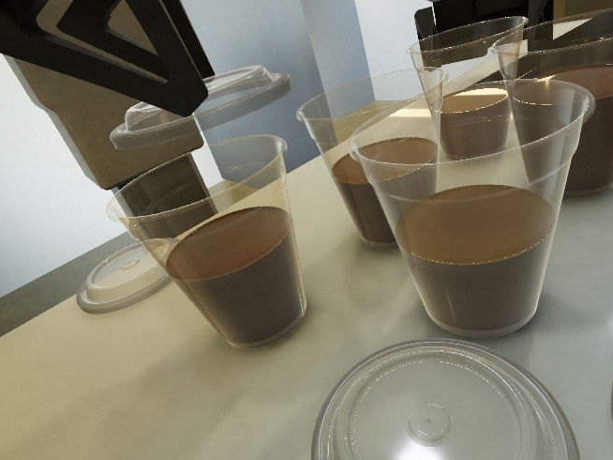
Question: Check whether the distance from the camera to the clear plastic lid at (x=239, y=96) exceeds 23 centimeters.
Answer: no

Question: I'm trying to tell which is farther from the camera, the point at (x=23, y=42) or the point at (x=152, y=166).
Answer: the point at (x=152, y=166)

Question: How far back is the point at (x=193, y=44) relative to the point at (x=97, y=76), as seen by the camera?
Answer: 7.3 centimeters

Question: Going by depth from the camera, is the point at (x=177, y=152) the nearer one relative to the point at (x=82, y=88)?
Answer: no

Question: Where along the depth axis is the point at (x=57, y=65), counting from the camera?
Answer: 14.9 centimeters

